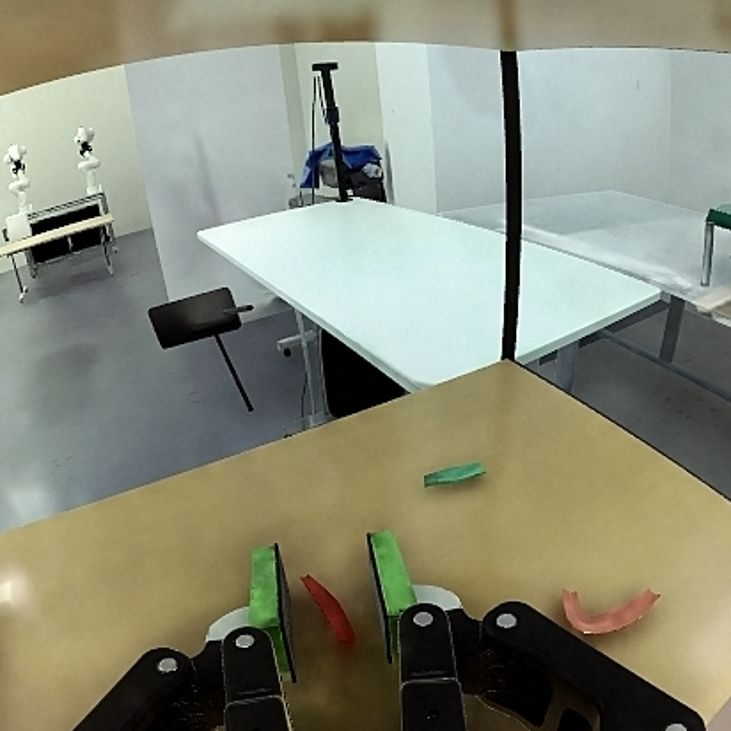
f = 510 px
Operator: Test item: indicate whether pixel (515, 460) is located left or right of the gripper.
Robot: Right, judging by the image.
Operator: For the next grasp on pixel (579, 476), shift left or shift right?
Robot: Looks like right.
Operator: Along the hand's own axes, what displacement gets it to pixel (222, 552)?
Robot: The gripper should go 3.6 cm left, 1.0 cm down and 2.1 cm forward.
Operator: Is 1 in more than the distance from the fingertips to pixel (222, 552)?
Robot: no
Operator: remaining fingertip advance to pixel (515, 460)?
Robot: Close to 4.8 cm.
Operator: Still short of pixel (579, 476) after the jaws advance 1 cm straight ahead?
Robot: yes
